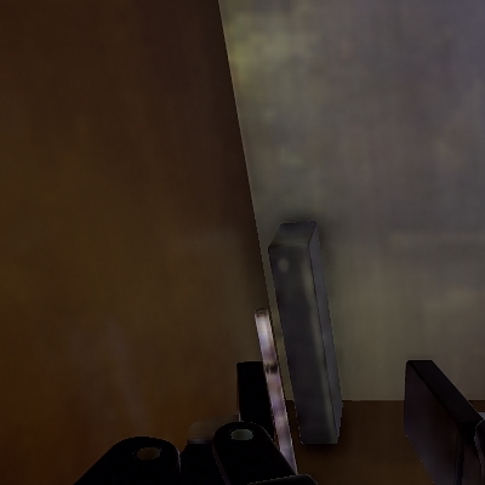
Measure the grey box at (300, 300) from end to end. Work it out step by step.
Real span ≈ 13.0 cm
Endpoints: (290, 223), (321, 443)
Span in pixels = √((321 − 290)² + (443 − 223)²) = 222 px
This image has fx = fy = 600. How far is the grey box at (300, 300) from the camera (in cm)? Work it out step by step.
Distance = focal length × real span ÷ span in pixels = 600 × 13.0 ÷ 222 = 35.1 cm
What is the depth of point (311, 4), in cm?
30.8
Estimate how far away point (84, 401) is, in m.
0.17
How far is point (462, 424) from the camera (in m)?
0.13
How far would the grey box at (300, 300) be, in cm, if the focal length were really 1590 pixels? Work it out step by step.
Distance = focal length × real span ÷ span in pixels = 1590 × 13.0 ÷ 222 = 93.1 cm
